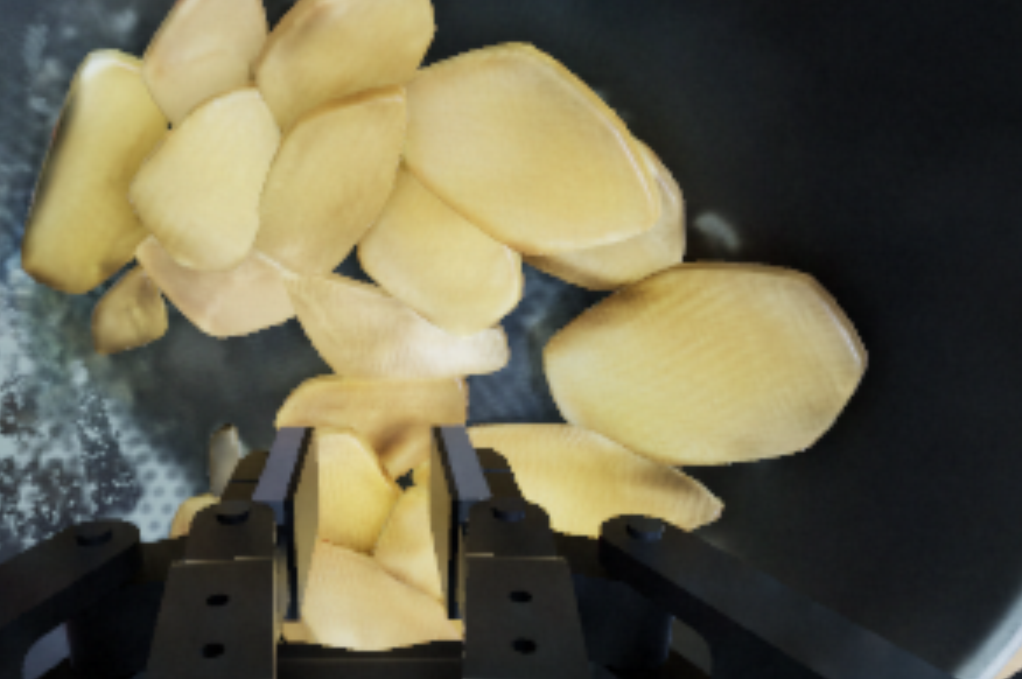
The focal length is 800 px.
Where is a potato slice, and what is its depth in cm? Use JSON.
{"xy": [208, 169], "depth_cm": 20.3}
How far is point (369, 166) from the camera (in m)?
0.202
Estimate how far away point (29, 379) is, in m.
0.243
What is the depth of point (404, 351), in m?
0.240
